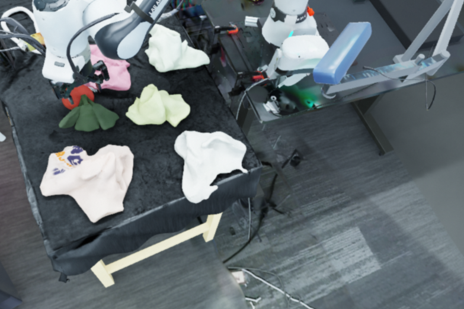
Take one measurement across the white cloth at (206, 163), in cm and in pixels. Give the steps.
Physical size ≈ 17.6 cm
Opposite edges: (183, 168), (243, 156)
Size in pixels = sqrt((243 - 183)^2 + (168 - 156)^2) = 61 px
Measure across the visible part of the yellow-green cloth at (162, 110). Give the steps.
Physical size ≈ 15.2 cm
Opposite edges: (135, 100), (184, 118)
Size in pixels = sqrt((184 - 135)^2 + (118 - 100)^2) = 52 px
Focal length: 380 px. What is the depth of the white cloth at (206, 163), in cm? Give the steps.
Depth = focal length * physical size / size in pixels = 380 * 17.6 / 61 = 109.6 cm
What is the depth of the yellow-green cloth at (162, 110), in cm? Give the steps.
Depth = focal length * physical size / size in pixels = 380 * 15.2 / 52 = 111.1 cm
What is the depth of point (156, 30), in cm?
127.2
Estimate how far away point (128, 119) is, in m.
1.131
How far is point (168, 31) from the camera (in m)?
1.316
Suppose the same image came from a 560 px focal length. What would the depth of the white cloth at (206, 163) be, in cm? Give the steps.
Depth = focal length * physical size / size in pixels = 560 * 17.6 / 61 = 161.6 cm
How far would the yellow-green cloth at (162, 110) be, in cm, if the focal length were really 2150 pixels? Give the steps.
Depth = focal length * physical size / size in pixels = 2150 * 15.2 / 52 = 628.5 cm
